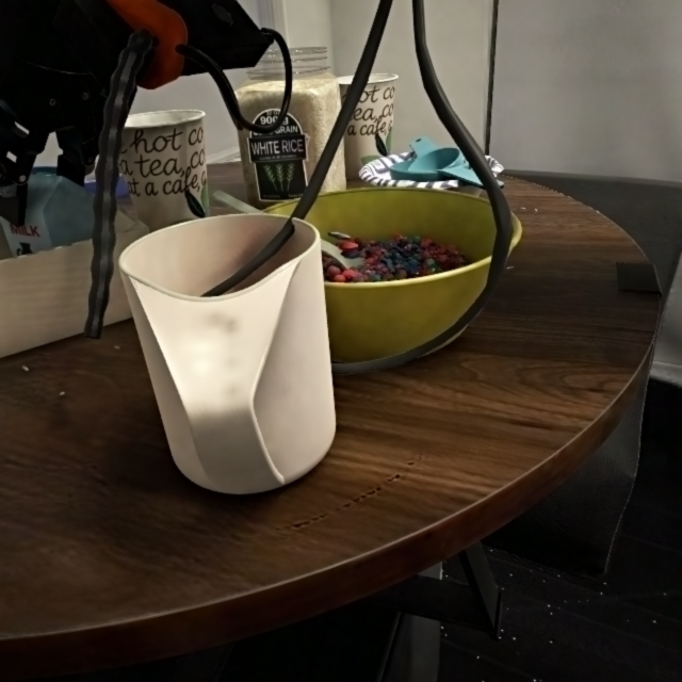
(1) whats closer to the camera the surface at x=667, y=616 or the white pitcher cup at pixel x=248, y=348
Format: JSON
Solution: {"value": "white pitcher cup at pixel x=248, y=348"}
(2) More than 1000 mm between the camera and the surface at x=649, y=227? Format: JSON
Solution: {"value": true}
(3) If you measured straight from the surface at x=418, y=628 to the white pitcher cup at pixel x=248, y=348 with a ruler, what would you get (mm)? Format: JSON
Solution: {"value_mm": 777}
(4) what's the real distance the surface at x=380, y=168 to the surface at x=667, y=616
(in mm) Format: JSON
Solution: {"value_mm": 1284}
(5) Determine the additional camera distance of the surface at x=179, y=677 over the surface at x=190, y=553. (in mm) Format: JSON
Solution: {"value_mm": 376}
